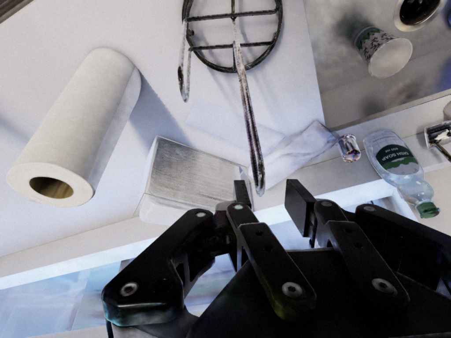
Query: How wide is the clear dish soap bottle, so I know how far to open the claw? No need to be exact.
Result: about 8 cm
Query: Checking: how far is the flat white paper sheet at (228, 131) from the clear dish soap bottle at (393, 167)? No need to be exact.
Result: about 37 cm
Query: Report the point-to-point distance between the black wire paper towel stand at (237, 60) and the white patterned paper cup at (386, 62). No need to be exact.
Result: about 44 cm
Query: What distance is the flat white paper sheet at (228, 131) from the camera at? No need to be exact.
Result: about 60 cm
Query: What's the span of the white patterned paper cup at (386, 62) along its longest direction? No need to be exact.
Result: about 13 cm
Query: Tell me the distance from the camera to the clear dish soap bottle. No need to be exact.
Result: about 54 cm
